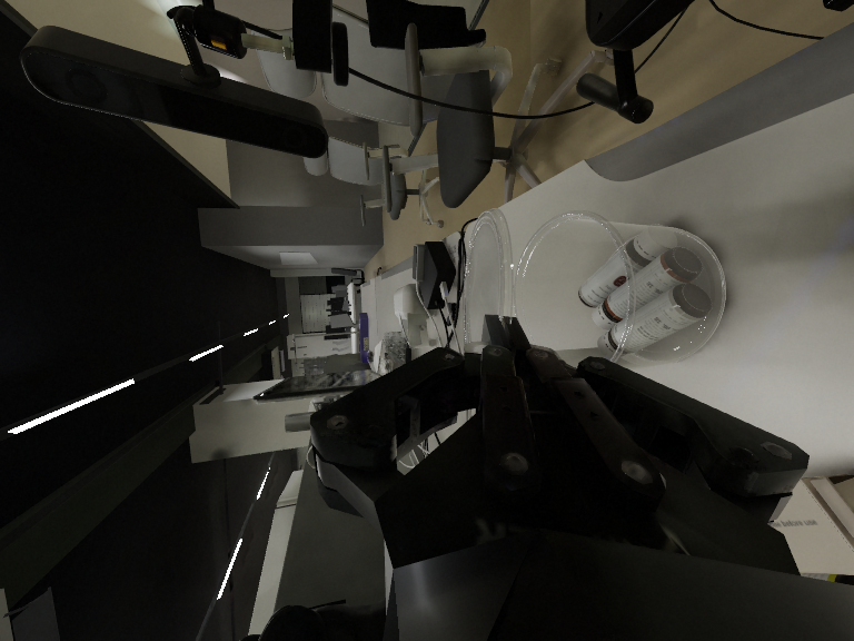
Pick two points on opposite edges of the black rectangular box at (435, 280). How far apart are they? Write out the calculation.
Actual size ≈ 14.5 cm
Edge pixels: (431, 309), (443, 241)
Apparent size = √((443 - 431)² + (309 - 241)²) = 69 px
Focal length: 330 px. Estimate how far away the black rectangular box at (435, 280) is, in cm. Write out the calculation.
Depth = focal length · actual size / apparent size = 330 · 14.5 / 69 = 69.3 cm
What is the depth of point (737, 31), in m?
0.78
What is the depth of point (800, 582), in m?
0.04
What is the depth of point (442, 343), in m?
0.75
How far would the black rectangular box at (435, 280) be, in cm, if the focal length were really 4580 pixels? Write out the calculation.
Depth = focal length · actual size / apparent size = 4580 · 14.5 / 69 = 962.5 cm
